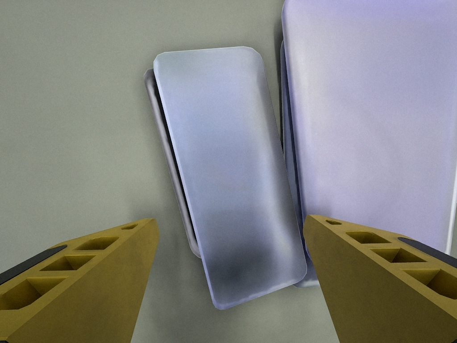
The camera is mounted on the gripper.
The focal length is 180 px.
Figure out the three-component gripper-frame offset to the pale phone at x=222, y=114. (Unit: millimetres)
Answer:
Left 5 mm, then up 52 mm, then forward 34 mm.
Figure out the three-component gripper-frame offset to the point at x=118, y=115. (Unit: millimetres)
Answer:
Left 80 mm, then up 47 mm, then forward 61 mm.
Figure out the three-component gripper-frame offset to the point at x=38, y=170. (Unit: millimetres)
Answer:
Left 153 mm, then up 5 mm, then forward 55 mm.
